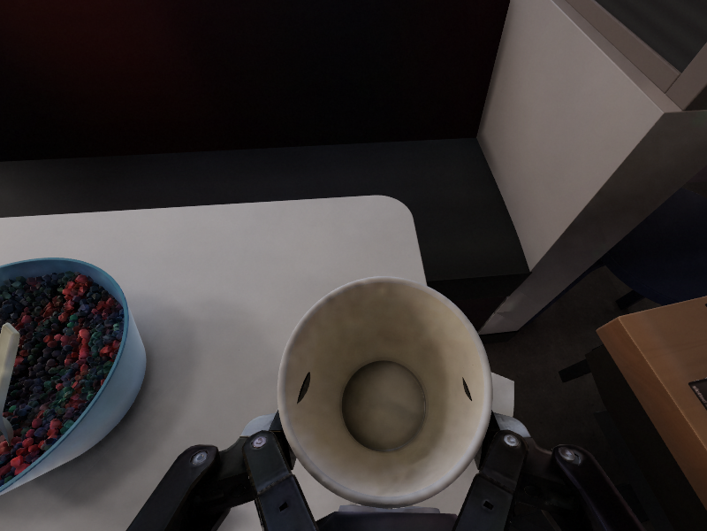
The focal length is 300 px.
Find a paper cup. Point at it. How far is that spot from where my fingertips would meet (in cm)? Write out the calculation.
Where the fingertips would meet: at (384, 375), depth ≈ 16.2 cm
Paper cup: at (361, 414), depth ≈ 21.1 cm
Ahead = object depth − fingertip depth = 21.1 − 16.2 = 4.9 cm
Right of the fingertips ≈ -1.6 cm
Down from the fingertips ≈ 4.4 cm
Straight-line distance = √(ahead² + right² + down²) = √(4.9² + (-1.6)² + 4.4²) = 6.8 cm
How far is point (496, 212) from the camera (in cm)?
69.6
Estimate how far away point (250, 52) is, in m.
0.637
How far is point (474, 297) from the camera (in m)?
0.718
